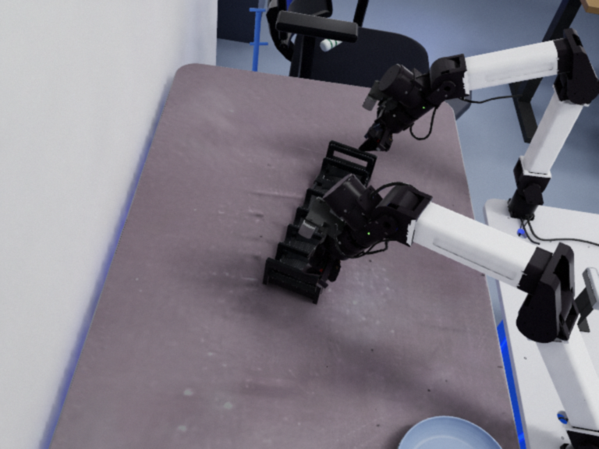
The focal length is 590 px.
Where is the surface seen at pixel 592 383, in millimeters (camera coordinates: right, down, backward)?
(438, 238, -876)

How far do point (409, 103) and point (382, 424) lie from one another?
61.5 centimetres

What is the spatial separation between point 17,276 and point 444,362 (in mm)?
753

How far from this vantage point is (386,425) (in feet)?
3.318

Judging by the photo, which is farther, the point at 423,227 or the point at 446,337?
the point at 446,337

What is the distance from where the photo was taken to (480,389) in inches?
42.55

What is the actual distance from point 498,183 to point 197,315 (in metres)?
1.902

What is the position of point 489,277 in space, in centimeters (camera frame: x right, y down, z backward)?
(73.1, 20.6, -225.7)

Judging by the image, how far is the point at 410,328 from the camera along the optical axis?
3.767 feet

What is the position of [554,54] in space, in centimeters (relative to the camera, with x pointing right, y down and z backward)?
(46.7, -31.3, -107.6)

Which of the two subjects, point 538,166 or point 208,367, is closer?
point 208,367

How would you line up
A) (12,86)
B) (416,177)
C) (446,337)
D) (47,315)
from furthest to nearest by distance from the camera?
(416,177)
(446,337)
(47,315)
(12,86)

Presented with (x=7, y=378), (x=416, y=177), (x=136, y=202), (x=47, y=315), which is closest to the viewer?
(x=7, y=378)

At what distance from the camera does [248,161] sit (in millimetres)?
1399

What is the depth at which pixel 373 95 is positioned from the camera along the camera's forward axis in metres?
1.190

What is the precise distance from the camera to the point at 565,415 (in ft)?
3.542

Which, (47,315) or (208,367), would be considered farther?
(208,367)

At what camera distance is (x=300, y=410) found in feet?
3.309

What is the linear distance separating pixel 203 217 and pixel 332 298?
33.3 centimetres

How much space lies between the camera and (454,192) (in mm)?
1424

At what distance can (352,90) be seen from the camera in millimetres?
1646

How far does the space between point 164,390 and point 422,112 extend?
28.63 inches

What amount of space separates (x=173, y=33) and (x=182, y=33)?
0.513 feet
